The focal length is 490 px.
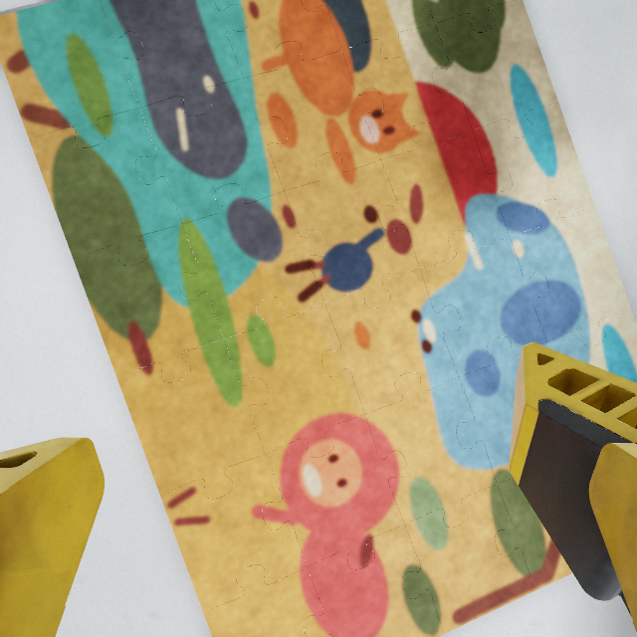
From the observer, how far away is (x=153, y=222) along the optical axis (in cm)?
20.5

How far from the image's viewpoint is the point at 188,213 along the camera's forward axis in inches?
8.15

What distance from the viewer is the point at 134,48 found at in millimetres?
206

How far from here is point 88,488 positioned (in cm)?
9.1

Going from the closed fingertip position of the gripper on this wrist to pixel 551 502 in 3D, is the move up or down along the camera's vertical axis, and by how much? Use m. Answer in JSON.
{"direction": "down", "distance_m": 0.023}

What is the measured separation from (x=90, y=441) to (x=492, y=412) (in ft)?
0.588

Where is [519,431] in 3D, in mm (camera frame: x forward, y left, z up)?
(139, -57, -32)

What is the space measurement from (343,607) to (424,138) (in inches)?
8.24

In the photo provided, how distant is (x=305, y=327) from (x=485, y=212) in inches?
3.88

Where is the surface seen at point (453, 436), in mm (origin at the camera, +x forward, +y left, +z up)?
(219, -60, -53)

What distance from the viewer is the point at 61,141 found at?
7.92 inches

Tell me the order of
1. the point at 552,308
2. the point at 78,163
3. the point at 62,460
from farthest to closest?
1. the point at 552,308
2. the point at 78,163
3. the point at 62,460

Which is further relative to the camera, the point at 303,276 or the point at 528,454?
the point at 303,276

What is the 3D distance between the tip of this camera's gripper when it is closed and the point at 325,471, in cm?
12.4

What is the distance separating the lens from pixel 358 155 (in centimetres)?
21.8

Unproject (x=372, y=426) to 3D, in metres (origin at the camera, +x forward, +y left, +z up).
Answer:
(0.214, -0.024, -0.047)

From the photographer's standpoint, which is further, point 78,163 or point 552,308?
point 552,308

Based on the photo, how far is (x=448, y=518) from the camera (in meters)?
0.218

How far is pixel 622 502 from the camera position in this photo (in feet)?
0.273

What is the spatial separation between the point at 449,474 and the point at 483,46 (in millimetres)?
197

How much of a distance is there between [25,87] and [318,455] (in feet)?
0.640

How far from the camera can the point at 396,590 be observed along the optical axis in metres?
0.213

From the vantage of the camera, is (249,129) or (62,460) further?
(249,129)

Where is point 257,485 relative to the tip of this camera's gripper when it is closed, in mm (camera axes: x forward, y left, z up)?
(114, 30, -43)

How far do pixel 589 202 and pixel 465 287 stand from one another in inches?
2.94

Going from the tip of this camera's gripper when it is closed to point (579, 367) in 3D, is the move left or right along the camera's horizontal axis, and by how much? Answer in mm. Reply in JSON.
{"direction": "right", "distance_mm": 70}

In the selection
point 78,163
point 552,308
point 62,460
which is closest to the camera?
point 62,460
